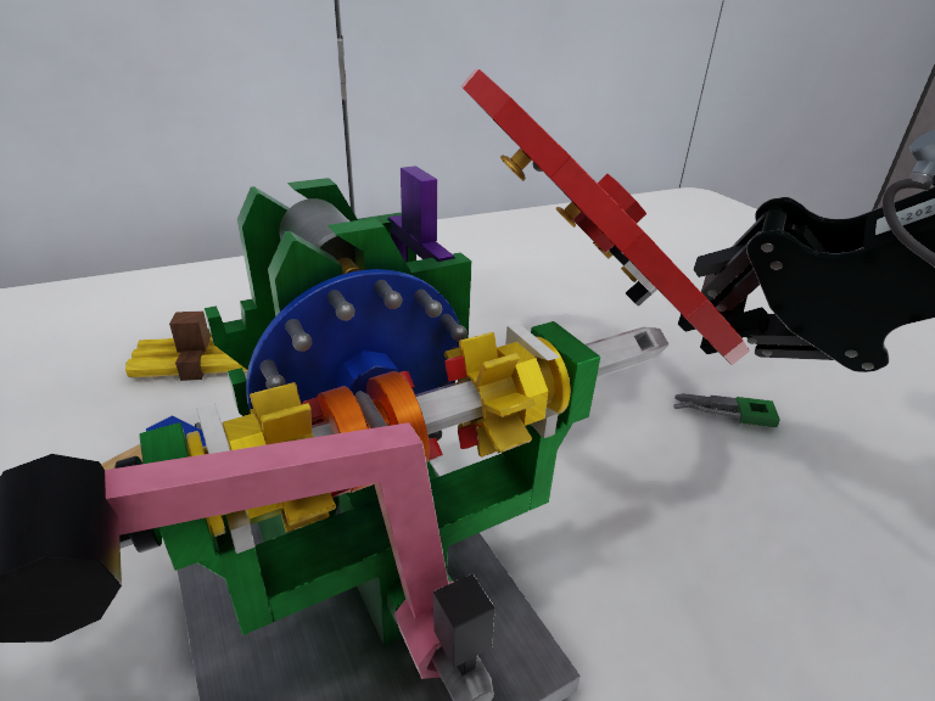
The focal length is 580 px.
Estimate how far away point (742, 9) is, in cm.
60.9
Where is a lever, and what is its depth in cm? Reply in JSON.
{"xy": [55, 598], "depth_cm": 8.9}
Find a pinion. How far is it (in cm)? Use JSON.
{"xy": [516, 374], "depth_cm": 16.9}
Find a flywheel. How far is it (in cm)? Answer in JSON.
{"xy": [616, 211], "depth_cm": 19.0}
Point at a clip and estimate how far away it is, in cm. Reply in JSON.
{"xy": [755, 416], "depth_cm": 32.2}
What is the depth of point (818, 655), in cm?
21.5
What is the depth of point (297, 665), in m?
0.19
